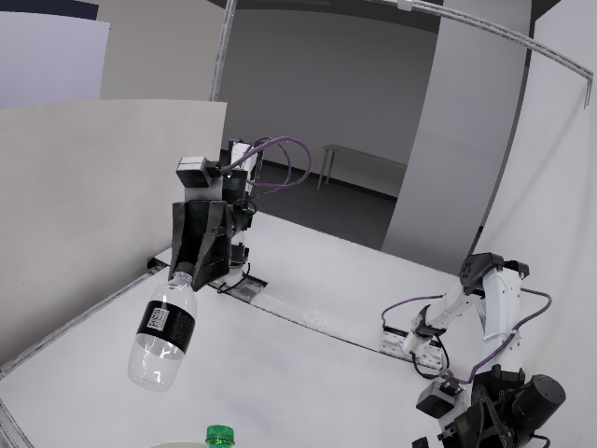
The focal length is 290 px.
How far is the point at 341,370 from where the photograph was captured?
0.683 meters

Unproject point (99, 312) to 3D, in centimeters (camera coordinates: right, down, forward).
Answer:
(-55.3, 24.5, 65.7)

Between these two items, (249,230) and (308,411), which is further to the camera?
(249,230)

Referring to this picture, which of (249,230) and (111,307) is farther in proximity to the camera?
(249,230)

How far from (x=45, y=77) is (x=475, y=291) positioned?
6.024 ft

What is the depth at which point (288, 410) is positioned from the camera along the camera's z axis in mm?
548

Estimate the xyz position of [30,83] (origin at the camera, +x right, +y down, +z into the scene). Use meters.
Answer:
(-1.252, -0.656, 0.840)

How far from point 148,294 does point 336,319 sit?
0.577 metres

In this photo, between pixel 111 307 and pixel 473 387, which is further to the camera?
pixel 111 307

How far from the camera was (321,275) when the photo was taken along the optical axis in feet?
3.542

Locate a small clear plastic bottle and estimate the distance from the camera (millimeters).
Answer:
(175,297), 289 millimeters

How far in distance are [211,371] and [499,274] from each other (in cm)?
63.0

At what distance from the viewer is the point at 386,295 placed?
1.033m

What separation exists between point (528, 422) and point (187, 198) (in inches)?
21.76

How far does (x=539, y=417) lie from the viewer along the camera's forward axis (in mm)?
206

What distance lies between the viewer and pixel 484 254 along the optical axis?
45.1cm

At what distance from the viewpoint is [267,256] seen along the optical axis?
1.134 m

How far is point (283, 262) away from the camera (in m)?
1.113
